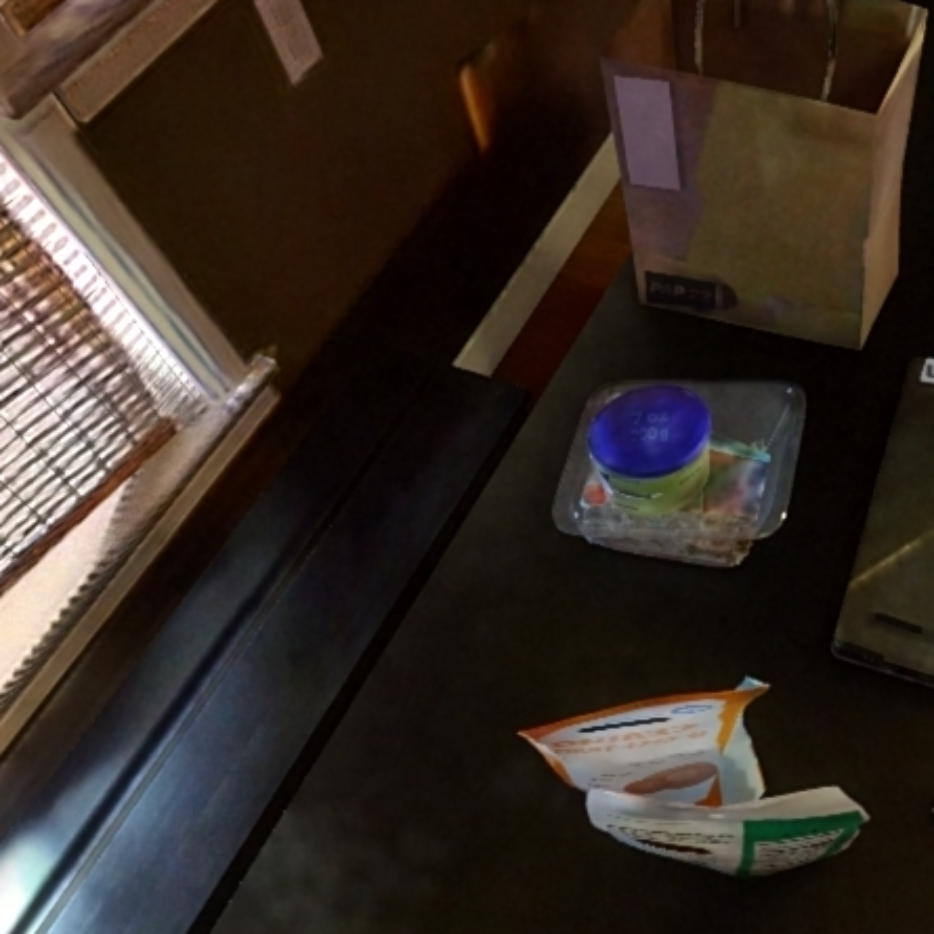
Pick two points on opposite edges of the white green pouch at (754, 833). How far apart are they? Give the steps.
Real size ≈ 13.6 cm
Edges: (609, 833), (857, 833)
Apparent size = 857 − 609 = 248 px
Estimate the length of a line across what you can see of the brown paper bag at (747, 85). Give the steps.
Real size ≈ 23.4 cm
Edges: (600, 69), (912, 104)
Apparent size = √((912 − 600)² + (104 − 69)²) = 314 px
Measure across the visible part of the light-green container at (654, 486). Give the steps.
Real size ≈ 8.0 cm
Edges: (608, 498), (709, 473)
Apparent size = √((709 − 608)² + (498 − 473)²) = 104 px
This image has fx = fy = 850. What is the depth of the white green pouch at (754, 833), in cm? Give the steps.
Distance = focal length × real size ÷ apparent size = 850 × 13.6 ÷ 248 = 46.6 cm
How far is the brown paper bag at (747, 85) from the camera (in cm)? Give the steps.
Distance = focal length × real size ÷ apparent size = 850 × 23.4 ÷ 314 = 63.3 cm
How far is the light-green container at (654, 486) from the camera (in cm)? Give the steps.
Distance = focal length × real size ÷ apparent size = 850 × 8.0 ÷ 104 = 65.4 cm
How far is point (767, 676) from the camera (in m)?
0.651
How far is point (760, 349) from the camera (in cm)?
81.3
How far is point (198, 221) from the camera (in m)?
1.082
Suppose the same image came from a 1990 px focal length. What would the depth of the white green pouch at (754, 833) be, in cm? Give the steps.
Distance = focal length × real size ÷ apparent size = 1990 × 13.6 ÷ 248 = 109.1 cm
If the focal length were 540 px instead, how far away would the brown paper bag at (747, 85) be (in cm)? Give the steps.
Distance = focal length × real size ÷ apparent size = 540 × 23.4 ÷ 314 = 40.2 cm
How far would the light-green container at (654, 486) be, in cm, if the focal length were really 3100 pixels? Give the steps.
Distance = focal length × real size ÷ apparent size = 3100 × 8.0 ÷ 104 = 238.5 cm
